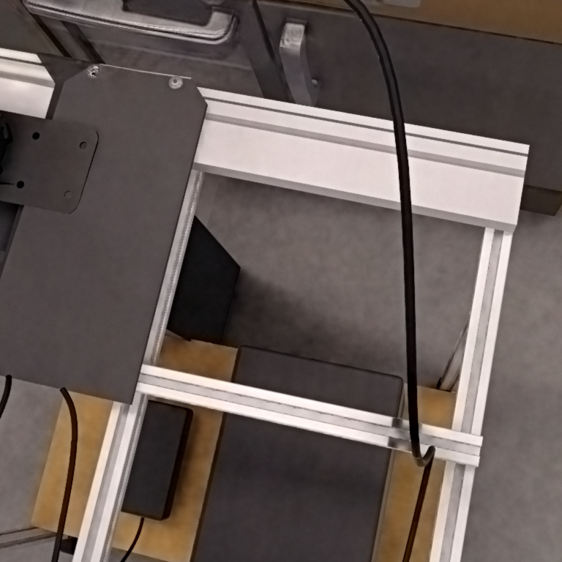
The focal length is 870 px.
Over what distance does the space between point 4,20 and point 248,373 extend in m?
0.58

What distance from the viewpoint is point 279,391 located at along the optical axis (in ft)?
2.68

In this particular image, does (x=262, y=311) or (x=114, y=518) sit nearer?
(x=114, y=518)

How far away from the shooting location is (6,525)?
131.2 cm

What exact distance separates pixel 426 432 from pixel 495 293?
11.2cm

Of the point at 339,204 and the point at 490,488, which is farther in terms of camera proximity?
the point at 339,204

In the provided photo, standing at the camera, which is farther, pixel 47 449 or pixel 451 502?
pixel 47 449

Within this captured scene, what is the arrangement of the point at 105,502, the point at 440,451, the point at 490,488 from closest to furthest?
the point at 440,451 → the point at 105,502 → the point at 490,488

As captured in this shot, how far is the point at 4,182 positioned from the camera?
25.89 inches

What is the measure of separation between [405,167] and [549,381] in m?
0.99

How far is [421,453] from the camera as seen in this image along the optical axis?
1.909 ft

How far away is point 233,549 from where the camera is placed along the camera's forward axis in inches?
31.22

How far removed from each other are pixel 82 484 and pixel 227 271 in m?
0.35

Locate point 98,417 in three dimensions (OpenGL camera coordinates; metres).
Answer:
(-0.239, -0.178, -1.146)

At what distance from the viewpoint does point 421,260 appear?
51.26 inches

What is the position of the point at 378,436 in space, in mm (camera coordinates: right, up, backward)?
(65, -103, -588)

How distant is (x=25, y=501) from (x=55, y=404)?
0.15 metres

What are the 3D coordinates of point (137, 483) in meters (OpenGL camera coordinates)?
(-0.178, -0.249, -1.085)

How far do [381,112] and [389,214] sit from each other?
0.924 ft

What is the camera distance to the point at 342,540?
30.79 inches

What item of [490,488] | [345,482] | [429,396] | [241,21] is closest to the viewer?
[345,482]

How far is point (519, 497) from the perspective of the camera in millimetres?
1220

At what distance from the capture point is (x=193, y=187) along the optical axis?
0.67 meters
